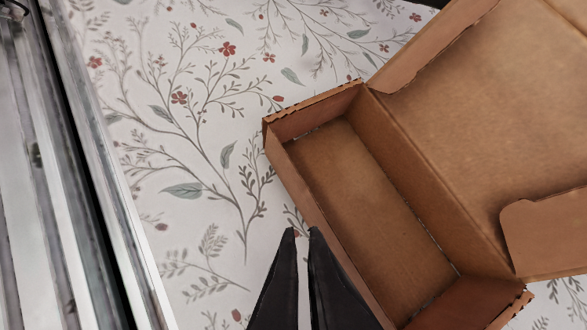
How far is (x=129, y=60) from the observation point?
220mm

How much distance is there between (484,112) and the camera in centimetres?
13.7

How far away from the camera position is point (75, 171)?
19.5 centimetres

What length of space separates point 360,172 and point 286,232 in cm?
12.9

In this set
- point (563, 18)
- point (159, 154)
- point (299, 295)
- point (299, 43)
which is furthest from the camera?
point (299, 43)

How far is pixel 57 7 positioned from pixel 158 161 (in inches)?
10.51

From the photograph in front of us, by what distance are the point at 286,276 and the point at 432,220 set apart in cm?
16.2

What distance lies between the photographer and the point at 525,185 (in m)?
0.13

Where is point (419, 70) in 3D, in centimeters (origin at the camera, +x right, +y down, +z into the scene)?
(6.9, -5.1, 12.1)

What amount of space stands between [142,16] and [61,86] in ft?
0.53

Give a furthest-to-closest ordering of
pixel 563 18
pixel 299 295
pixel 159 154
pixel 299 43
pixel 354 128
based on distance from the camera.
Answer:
pixel 299 43, pixel 354 128, pixel 159 154, pixel 299 295, pixel 563 18

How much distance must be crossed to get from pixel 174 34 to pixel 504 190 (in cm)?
32.0

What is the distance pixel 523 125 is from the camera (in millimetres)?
128

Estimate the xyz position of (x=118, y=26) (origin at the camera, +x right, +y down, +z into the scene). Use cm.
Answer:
(-18.7, -14.8, 23.3)

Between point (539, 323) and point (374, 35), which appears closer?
point (539, 323)

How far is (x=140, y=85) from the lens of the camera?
21.2 cm

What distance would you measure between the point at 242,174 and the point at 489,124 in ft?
0.58

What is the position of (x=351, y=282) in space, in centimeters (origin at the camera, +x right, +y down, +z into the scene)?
(1.8, 3.7, 6.9)

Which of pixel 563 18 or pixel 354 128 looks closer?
pixel 563 18

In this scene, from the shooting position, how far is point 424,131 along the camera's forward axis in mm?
158

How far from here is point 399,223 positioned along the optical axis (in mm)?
194

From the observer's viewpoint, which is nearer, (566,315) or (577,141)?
(577,141)

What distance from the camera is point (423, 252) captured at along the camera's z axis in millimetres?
188
